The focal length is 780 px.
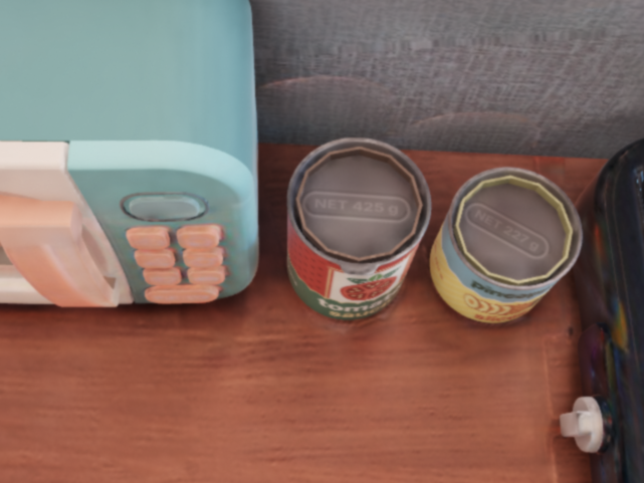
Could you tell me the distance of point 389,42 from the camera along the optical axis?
0.381m

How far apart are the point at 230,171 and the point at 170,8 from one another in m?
0.070

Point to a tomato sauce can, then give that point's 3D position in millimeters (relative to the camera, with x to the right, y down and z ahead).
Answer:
(354, 298), at (16, 28, 381)

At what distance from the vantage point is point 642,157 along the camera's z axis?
0.412 metres

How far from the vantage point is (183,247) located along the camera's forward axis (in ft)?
1.108

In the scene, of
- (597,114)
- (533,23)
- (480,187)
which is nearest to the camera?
(533,23)

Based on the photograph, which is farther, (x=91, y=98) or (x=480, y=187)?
(x=480, y=187)

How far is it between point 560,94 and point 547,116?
2.2 cm

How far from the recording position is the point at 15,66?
11.40 inches

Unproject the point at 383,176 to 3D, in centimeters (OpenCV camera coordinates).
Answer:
(2.9, -3.1, 36.7)

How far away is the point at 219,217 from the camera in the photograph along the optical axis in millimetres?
318

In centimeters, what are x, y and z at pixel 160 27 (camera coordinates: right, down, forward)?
(-6.2, -8.2, 30.0)

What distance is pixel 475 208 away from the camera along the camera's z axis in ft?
1.281

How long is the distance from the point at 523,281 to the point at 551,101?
0.114 m

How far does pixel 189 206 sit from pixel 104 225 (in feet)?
0.138

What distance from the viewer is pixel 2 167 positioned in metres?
0.274

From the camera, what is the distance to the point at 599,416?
1.203 feet

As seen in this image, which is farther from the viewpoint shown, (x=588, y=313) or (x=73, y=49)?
(x=588, y=313)
